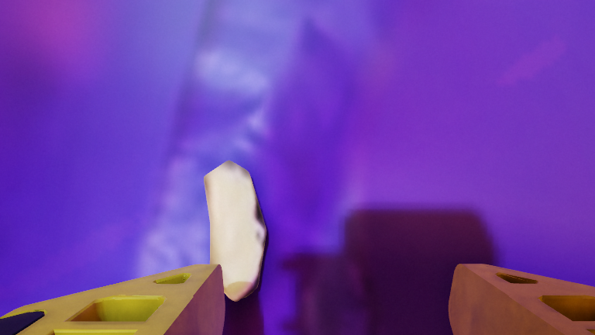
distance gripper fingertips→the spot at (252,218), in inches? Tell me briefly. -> The gap is 1.4 inches.
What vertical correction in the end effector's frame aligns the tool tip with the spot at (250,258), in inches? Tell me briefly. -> It's 0.4 inches down in the gripper's frame.
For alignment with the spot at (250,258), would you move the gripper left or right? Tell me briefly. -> Pretty sure it's left.
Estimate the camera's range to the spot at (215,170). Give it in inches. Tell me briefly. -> 4.9 inches.
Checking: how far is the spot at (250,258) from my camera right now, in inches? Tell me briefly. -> It's about 4.9 inches away.
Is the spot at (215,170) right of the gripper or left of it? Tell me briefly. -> Left, judging by the image.
